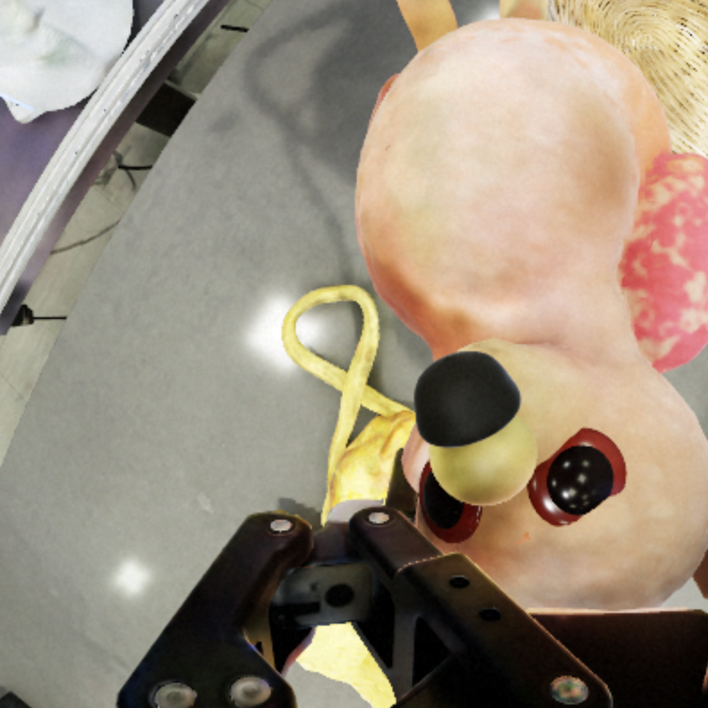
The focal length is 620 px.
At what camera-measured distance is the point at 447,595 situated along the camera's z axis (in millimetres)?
85

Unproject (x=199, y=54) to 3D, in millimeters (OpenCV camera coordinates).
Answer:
(-396, -737, 1389)

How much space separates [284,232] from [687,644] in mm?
354

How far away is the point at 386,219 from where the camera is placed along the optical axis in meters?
0.138

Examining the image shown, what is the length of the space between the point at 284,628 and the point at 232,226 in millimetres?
329

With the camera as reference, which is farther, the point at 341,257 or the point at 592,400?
the point at 341,257

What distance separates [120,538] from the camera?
0.444 meters

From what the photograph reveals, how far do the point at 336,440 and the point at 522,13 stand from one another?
0.282 meters

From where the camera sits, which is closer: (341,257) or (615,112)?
(615,112)

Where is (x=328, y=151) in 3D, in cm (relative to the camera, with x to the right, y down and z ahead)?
(-1.8, -13.0, 38.5)

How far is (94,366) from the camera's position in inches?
17.29

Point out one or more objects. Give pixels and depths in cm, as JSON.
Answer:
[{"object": "plush toy", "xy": [569, 181], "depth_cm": 12.2}]

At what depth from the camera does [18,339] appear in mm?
1573

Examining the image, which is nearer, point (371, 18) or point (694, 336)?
point (694, 336)

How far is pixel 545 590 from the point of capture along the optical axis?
11.0 cm

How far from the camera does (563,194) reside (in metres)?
0.122

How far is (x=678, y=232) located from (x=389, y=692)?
307 millimetres

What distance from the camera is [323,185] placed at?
0.387m
